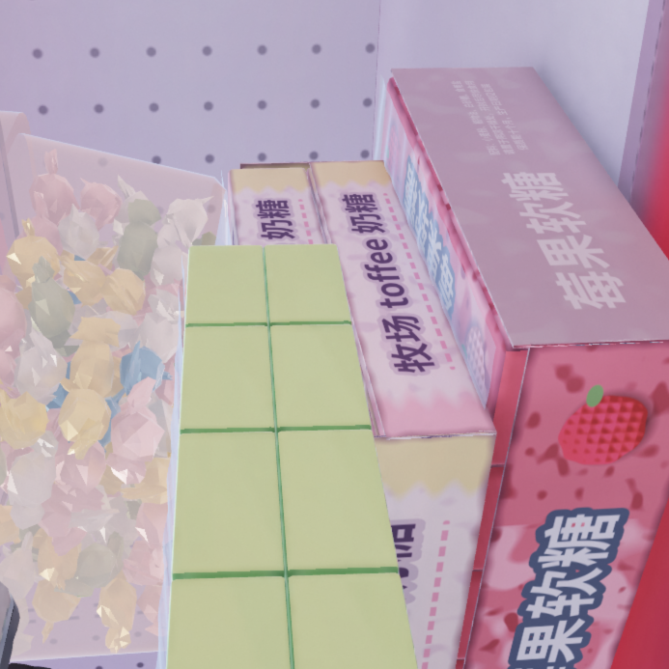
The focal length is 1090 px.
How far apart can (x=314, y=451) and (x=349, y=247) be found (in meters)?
0.143

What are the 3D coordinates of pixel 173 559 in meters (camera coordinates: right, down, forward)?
(-0.014, 0.020, 0.095)

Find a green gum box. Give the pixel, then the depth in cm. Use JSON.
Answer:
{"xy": [256, 567], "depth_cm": 9.4}

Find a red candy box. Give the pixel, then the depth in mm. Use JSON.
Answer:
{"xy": [583, 511], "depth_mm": 217}

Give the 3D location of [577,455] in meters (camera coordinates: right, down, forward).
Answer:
(0.046, 0.023, 0.208)

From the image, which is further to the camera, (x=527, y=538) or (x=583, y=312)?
(x=527, y=538)

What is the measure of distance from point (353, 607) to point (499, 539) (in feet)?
0.438

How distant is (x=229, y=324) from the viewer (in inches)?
5.08

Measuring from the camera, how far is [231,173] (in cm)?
27.9

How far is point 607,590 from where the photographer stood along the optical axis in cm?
23.3

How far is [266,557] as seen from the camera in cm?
9.5

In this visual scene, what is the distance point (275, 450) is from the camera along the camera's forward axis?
0.108m

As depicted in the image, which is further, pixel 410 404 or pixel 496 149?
pixel 496 149

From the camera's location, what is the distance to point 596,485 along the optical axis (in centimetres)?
21.3

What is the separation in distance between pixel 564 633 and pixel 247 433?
0.502ft

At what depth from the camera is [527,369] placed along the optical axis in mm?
194

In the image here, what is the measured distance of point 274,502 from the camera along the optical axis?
10.1 cm

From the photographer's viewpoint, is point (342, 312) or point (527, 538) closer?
point (342, 312)
